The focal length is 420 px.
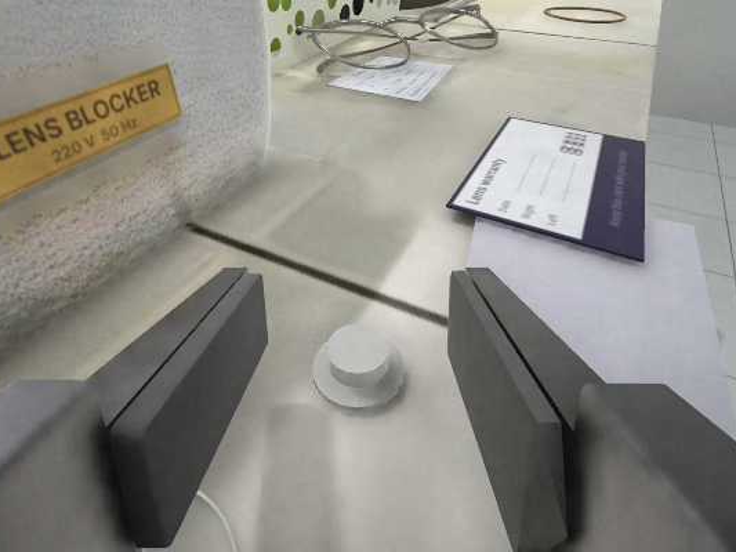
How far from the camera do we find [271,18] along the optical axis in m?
0.230

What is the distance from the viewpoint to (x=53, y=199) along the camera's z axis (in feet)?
0.294

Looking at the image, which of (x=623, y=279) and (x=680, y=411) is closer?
(x=680, y=411)

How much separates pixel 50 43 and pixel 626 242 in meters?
0.143

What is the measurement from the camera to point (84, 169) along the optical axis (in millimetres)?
93

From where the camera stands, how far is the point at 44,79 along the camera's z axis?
3.15 inches

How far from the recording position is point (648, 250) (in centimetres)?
12.1

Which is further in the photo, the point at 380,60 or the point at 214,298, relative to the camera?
the point at 380,60

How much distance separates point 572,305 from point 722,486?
3.41 inches

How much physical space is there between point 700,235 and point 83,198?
200.9 centimetres

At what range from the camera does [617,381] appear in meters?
0.089

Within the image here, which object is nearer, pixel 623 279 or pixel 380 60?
pixel 623 279

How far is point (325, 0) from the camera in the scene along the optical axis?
265 mm

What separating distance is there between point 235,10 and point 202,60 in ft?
0.059

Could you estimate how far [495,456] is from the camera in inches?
1.89

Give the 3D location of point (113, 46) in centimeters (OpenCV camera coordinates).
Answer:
(-5.4, -4.9, 8.9)

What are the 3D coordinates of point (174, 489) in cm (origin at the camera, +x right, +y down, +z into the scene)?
(-1.9, 2.1, 4.2)
